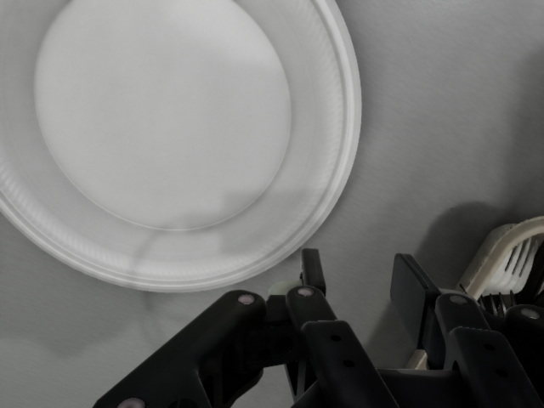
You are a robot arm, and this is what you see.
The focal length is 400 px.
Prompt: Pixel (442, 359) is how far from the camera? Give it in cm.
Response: 12.4 centimeters

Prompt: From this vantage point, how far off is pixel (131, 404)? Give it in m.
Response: 0.078 meters

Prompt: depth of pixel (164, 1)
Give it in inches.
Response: 8.6 inches

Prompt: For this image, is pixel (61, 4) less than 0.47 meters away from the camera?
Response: Yes

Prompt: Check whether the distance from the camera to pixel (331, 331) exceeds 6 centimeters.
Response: Yes

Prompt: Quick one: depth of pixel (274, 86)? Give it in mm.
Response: 235 millimeters

